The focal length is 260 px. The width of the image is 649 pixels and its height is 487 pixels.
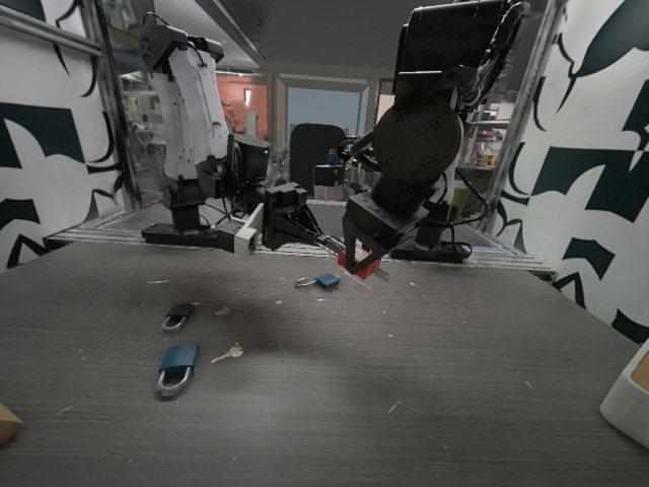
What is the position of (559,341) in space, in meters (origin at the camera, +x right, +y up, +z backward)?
(0.373, -0.155, -0.412)

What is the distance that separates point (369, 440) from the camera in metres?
0.257

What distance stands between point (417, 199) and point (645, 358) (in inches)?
13.36

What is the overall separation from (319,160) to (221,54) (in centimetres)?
168.5

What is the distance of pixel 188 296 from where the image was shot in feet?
1.484

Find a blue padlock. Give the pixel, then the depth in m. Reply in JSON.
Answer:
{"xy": [177, 360], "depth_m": 0.311}

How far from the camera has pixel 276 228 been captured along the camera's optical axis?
15.76 inches

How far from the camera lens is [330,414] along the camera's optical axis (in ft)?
0.915

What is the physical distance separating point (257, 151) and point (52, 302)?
0.405 m

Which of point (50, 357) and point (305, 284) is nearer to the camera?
point (50, 357)

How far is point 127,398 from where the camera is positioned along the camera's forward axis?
0.280 meters

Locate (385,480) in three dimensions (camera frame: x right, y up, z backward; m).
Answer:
(0.054, -0.208, -0.228)

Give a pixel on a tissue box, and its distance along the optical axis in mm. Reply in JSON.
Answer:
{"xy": [623, 412], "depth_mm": 277}

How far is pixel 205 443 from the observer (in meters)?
0.245

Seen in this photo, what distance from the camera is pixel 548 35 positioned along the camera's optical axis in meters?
0.698

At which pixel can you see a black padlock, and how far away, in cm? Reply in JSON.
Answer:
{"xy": [179, 315], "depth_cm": 39.0}

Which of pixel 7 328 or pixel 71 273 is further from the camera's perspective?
pixel 71 273

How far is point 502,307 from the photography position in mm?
489

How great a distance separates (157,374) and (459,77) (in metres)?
0.402
